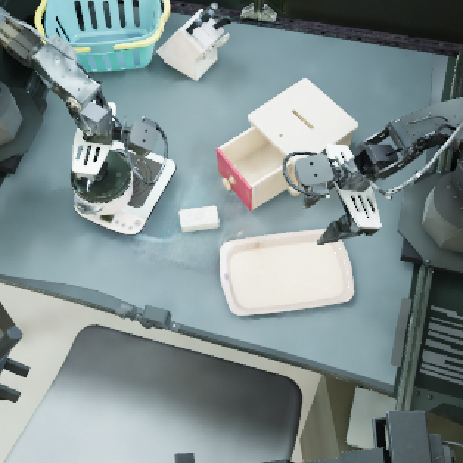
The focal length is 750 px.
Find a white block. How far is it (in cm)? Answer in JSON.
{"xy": [202, 223], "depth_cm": 142.5}
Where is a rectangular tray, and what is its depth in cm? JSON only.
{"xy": [292, 255], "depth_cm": 139.0}
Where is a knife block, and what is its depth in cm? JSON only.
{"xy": [179, 58], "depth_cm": 160.1}
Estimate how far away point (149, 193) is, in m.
1.457
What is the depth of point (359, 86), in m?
1.568
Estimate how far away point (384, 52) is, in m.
1.604
